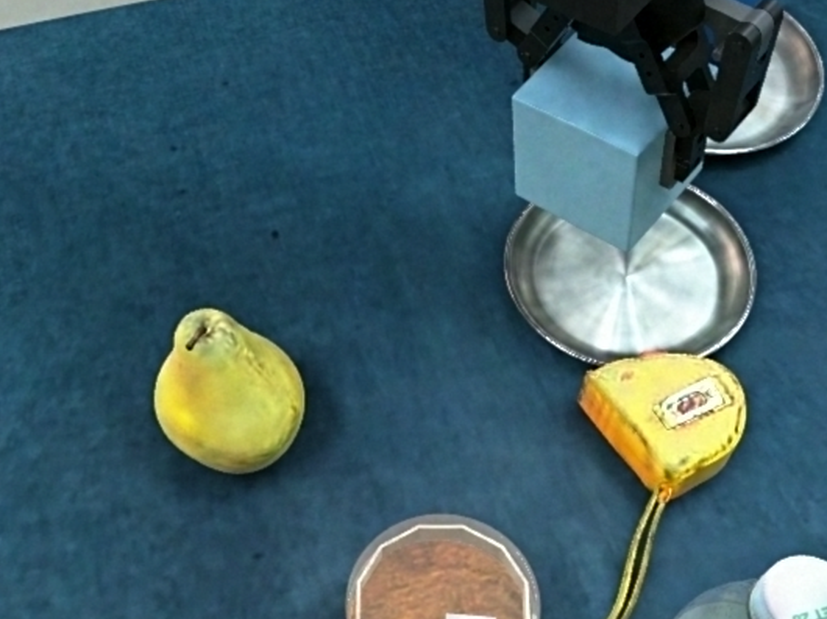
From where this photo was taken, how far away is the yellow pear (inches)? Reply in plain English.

From the viewpoint of this photo, the yellow pear is 22 in away.

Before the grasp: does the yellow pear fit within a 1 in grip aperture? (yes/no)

no

